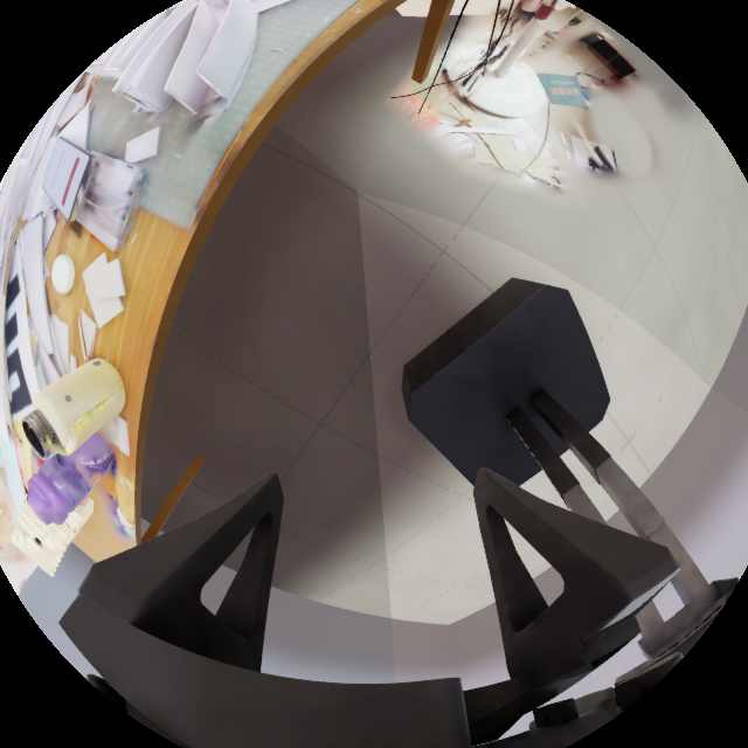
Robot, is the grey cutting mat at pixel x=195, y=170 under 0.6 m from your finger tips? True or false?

True

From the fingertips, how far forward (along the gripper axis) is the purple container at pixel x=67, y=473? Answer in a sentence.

The fingertips would draw level with the purple container after a forward move of 0.068 m.

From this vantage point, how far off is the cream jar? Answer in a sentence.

The cream jar sits 0.188 m from the camera.

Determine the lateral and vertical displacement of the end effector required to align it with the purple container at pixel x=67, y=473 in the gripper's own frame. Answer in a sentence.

The in-plane displacement from the gripper axis to the purple container at pixel x=67, y=473 amounts to 0.403 m left and 0.122 m down.

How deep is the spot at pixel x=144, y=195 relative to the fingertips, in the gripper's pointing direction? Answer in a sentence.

Only counting the approach direction, the spot at pixel x=144, y=195 is forward of the fingertip plane by 0.155 m.

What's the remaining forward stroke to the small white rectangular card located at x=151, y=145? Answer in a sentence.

Only counting the approach direction, the small white rectangular card located at x=151, y=145 is forward of the fingertip plane by 0.151 m.

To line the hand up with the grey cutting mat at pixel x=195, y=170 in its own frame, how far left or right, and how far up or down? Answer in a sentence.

The in-plane displacement from the gripper axis to the grey cutting mat at pixel x=195, y=170 amounts to 0.157 m left and 0.177 m up.

